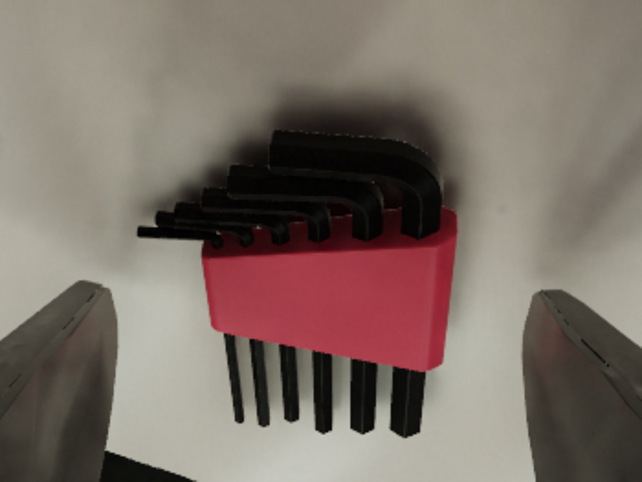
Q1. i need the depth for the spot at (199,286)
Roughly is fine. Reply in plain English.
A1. The spot at (199,286) sits about 16 centimetres away.

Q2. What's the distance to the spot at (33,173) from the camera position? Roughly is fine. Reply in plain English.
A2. I'd say 14 centimetres.

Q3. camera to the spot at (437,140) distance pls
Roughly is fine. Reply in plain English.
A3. 14 centimetres or so.

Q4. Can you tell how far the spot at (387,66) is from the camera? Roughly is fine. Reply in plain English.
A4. Close to 13 centimetres.

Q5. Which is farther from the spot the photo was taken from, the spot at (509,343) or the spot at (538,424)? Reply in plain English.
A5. That would be the spot at (509,343).

